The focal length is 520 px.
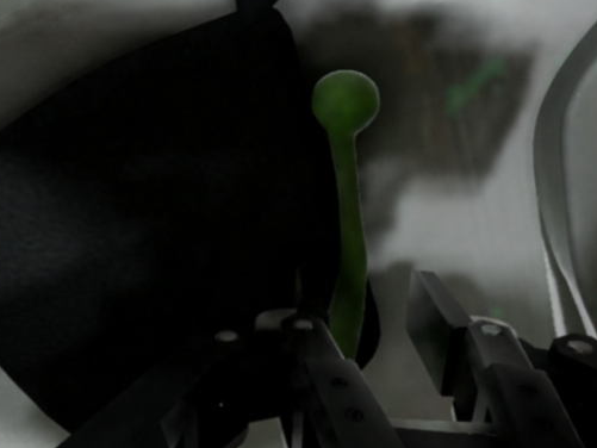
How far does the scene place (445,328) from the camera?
139mm

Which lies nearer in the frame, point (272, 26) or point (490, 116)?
point (272, 26)

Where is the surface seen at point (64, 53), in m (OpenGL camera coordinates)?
(-0.062, 0.046, -0.135)

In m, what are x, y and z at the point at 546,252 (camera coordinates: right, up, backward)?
(0.102, -0.012, -0.222)

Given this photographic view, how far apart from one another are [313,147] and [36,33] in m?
0.079

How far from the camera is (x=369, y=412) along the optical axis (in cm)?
9.0

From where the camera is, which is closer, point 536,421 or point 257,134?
point 536,421

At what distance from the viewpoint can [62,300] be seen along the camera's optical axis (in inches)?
6.69

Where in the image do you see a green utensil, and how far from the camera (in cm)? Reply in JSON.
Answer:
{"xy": [335, 103], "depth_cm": 13.3}

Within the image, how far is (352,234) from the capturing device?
0.523 ft

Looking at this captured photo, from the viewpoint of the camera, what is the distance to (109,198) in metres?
0.153

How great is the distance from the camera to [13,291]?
16.4 centimetres

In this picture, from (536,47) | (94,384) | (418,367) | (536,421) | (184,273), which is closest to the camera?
(536,421)

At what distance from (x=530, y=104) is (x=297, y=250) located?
83 millimetres

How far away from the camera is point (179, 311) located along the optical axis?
0.590 feet

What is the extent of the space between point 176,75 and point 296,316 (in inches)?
2.70

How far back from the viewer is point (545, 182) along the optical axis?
19.7 centimetres

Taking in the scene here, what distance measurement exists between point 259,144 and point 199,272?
0.167ft
